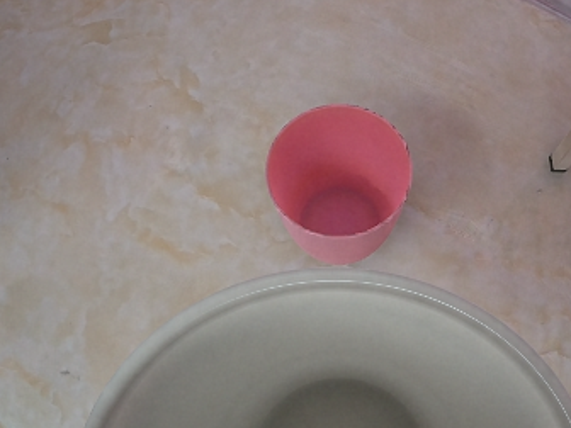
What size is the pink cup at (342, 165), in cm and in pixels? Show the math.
Actual span ≈ 8.7 cm
Endpoints: (301, 247), (370, 110)
Span in the image = √((370 − 301)² + (247 − 110)²) = 153 px
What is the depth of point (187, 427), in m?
0.114
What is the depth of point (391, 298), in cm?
8.1
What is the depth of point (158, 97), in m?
0.410
